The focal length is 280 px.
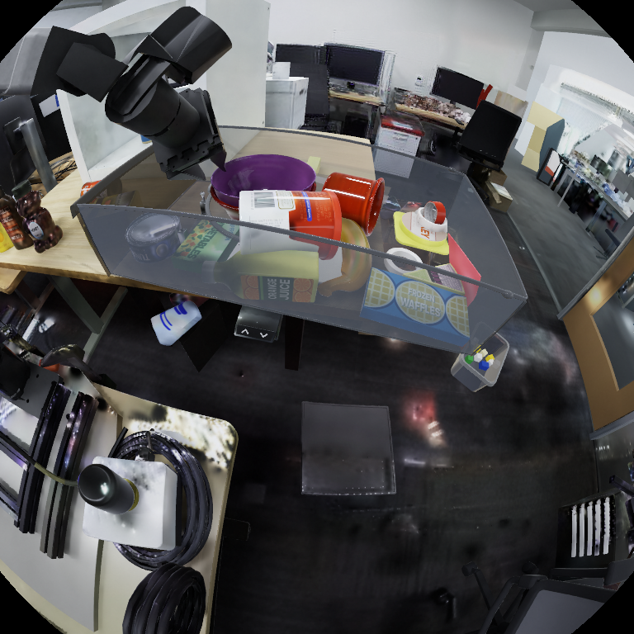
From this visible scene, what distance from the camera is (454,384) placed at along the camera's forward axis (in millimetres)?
1228

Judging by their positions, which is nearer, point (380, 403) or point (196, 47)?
point (196, 47)

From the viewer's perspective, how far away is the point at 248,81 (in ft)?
1.64

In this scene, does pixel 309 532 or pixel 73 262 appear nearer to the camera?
pixel 73 262

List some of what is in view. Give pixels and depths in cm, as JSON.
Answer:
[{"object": "white box", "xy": [144, 489], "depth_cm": 16.8}]

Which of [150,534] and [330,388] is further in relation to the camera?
[330,388]

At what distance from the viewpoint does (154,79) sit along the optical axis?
0.14m

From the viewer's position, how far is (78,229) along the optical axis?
386 millimetres

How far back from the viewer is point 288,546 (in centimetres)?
77.0

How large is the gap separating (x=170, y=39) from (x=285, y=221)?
0.22 meters

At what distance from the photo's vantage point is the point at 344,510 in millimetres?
872

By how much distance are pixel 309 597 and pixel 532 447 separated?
125.4cm

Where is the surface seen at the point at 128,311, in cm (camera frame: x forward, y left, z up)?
(127.8, 102.0, 2.9)

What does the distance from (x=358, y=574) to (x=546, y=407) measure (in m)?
1.32

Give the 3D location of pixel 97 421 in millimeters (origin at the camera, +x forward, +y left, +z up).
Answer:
(254, 270, -129)

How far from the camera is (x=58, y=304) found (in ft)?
4.07

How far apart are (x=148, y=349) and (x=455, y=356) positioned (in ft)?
5.04

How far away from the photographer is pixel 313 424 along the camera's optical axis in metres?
0.92
